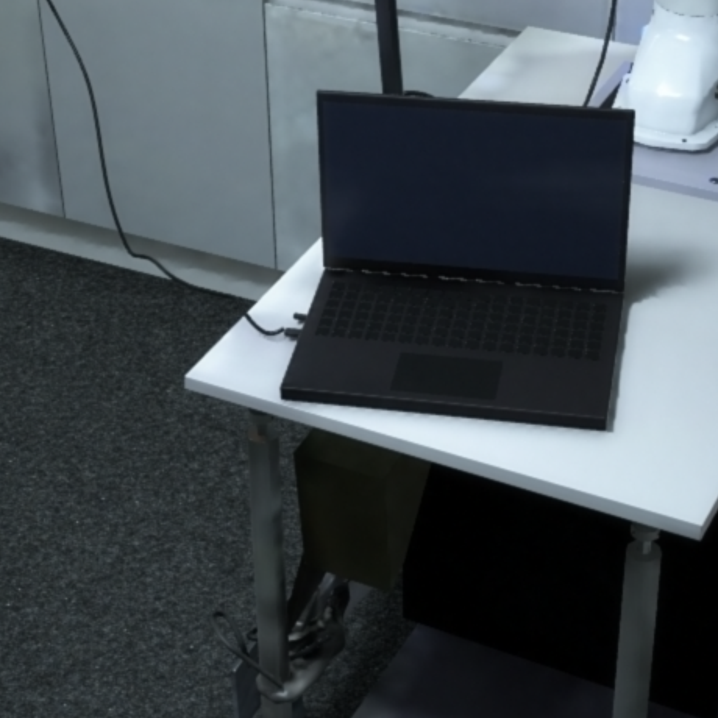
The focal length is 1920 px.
Assess if the spot at pixel [306, 292] is at a larger distance from the camera than the spot at pixel [183, 639]. Answer yes or no. Answer: No
Estimate the true distance between the laptop at [355, 351] and the spot at pixel [420, 537]. Answer: 0.64 m
is the laptop at [355, 351] nearer to camera compared to the spot at pixel [420, 537]
Answer yes or no. Answer: Yes
